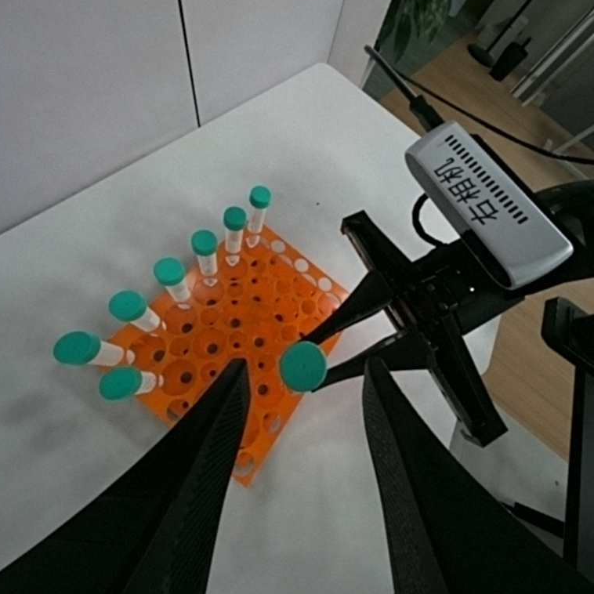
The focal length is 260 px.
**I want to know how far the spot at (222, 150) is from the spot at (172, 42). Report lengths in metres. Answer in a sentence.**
The estimated distance from the spot at (172, 42) to the spot at (222, 150) is 0.134 m.

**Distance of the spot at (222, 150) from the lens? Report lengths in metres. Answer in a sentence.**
Seen from the camera, the spot at (222, 150) lies at a depth of 0.388 m.

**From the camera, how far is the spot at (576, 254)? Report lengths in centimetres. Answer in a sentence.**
The distance from the camera to the spot at (576, 254) is 9.1 cm.

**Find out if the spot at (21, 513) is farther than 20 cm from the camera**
Yes.

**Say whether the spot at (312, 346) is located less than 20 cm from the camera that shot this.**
Yes.

